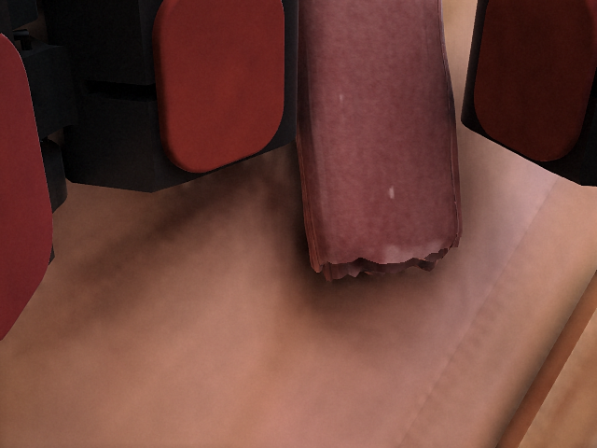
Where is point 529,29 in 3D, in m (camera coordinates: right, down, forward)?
(0.045, -0.038, 0.127)

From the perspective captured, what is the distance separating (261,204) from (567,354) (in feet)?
0.30

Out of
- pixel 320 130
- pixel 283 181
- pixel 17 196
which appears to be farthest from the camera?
pixel 283 181

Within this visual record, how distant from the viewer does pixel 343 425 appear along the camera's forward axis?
0.539 feet

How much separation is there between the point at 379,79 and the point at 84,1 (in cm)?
6.7

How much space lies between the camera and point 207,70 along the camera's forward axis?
0.12 meters

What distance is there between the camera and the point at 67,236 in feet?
0.51

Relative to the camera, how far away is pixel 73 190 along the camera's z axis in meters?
0.16

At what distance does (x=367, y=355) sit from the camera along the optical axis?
0.546ft

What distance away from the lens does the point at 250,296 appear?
16.3cm

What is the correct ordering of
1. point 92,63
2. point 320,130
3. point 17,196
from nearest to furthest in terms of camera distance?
point 17,196
point 92,63
point 320,130

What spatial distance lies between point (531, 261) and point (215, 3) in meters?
0.11

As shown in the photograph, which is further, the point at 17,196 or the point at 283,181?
the point at 283,181

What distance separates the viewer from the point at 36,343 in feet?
0.51

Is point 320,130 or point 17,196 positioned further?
point 320,130

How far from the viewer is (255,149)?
13.2 cm

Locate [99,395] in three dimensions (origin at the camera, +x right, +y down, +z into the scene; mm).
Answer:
(-48, 41, 156)

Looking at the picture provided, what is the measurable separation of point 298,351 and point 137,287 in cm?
4.3

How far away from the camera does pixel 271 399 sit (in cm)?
16.2

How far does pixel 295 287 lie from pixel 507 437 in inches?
2.80

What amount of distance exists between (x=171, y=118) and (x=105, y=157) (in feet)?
0.05

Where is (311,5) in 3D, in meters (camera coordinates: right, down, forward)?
(0.003, -0.049, 0.147)

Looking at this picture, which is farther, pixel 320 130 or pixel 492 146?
pixel 492 146
